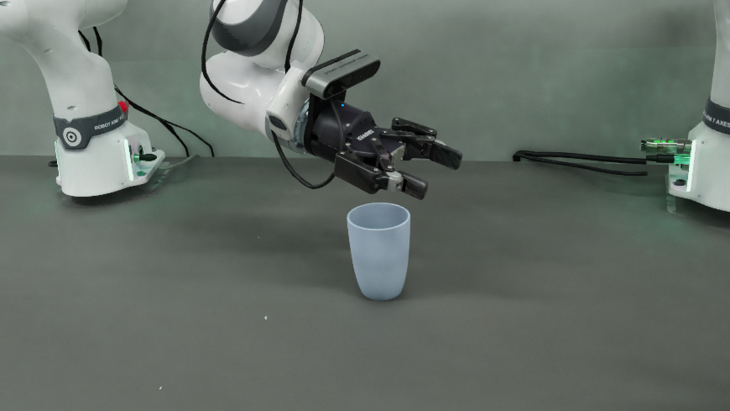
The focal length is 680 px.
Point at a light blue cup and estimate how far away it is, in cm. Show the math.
Position in the image: (375, 258)
Opposite edges: (378, 202), (378, 299)
Apparent size = 299 - 202 = 97 px
True size ≈ 12.2 cm
Distance from the camera = focal length × true size / apparent size = 680 × 12.2 / 97 = 85.5 cm
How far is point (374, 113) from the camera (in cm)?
129.6
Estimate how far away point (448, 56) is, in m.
1.220
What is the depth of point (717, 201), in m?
0.935
